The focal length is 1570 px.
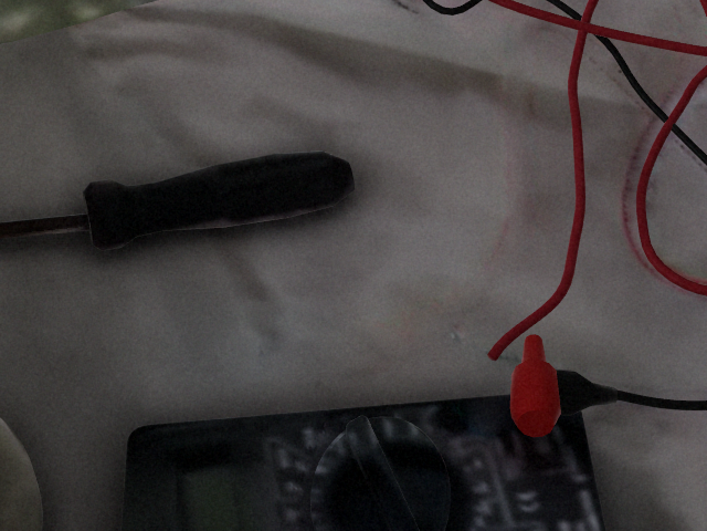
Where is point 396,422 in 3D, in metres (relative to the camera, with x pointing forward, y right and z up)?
(0.435, 0.012, -0.043)

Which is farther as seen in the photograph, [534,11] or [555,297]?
[534,11]

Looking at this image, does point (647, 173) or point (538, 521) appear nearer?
point (538, 521)

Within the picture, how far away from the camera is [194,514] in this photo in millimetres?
420

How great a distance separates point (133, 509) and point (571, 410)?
0.123 m

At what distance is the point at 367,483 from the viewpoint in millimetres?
423

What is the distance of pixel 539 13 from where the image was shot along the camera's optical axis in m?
0.539

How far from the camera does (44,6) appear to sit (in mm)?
1521

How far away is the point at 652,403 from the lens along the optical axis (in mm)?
461

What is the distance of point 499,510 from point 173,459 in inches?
3.54

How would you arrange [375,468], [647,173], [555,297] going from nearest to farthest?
[375,468]
[555,297]
[647,173]

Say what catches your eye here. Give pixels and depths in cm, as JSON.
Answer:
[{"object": "black screwdriver", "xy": [114, 224], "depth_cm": 48.8}]

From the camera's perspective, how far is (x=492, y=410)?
17.63 inches

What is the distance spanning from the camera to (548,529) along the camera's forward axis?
0.427 metres

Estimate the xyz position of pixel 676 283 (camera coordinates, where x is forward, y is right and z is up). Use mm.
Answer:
(501, 103, -6)

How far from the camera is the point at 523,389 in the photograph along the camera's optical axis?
1.399ft

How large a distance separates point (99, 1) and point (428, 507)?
1184 mm
